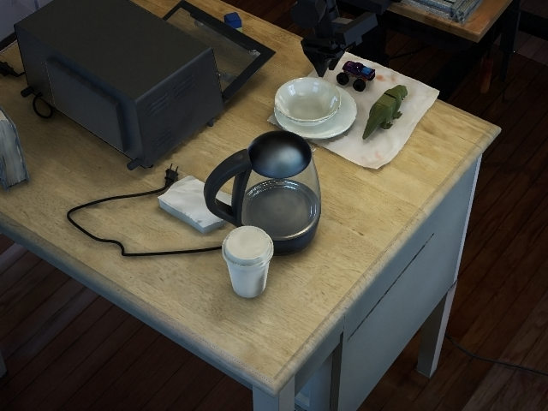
The distance from the camera to the white paper cup at column 245, row 288 is 6.2 ft.
A string stretched from the glass electric kettle at column 281, row 205 to the surface at column 112, row 20 would measure 1.8 ft.
Comparing how far the glass electric kettle at column 281, row 205 and the white bowl at column 300, row 104 are from the camera, the nearer is the glass electric kettle.
